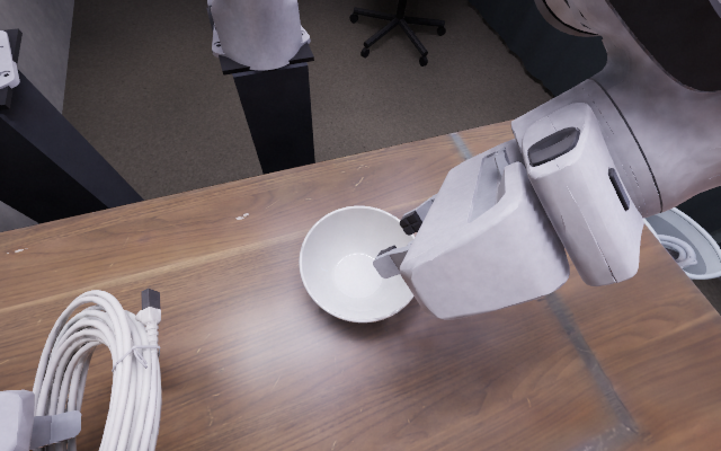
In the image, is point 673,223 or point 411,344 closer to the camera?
point 411,344

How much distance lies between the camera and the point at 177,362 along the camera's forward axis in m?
0.36

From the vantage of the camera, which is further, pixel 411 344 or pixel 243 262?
pixel 243 262

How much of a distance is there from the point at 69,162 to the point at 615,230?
0.88 m

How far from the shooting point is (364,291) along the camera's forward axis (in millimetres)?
405

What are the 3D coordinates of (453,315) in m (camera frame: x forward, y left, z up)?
(0.166, -0.048, -0.046)

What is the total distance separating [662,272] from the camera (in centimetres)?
46.2

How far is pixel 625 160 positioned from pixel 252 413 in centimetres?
38.6

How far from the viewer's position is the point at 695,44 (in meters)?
0.12

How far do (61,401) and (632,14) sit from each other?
0.42m

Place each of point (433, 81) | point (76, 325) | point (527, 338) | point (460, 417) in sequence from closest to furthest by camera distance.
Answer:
point (76, 325)
point (460, 417)
point (527, 338)
point (433, 81)

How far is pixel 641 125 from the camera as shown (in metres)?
0.15

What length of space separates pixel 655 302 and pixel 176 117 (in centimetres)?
193.5

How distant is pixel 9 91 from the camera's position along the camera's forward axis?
0.52 meters

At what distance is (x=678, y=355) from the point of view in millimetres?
407

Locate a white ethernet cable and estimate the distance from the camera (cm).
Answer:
(141,385), 20.0 cm

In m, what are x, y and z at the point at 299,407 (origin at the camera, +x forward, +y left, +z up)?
(0.349, 0.067, -0.198)

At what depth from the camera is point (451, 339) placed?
1.295 ft
